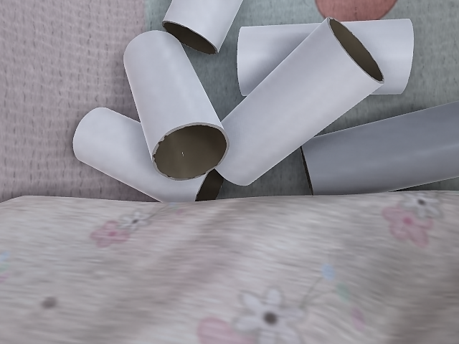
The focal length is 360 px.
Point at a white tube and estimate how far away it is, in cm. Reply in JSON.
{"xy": [317, 61], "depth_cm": 17.1}
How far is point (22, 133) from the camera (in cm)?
24.4
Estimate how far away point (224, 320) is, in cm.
13.5
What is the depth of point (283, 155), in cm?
21.0
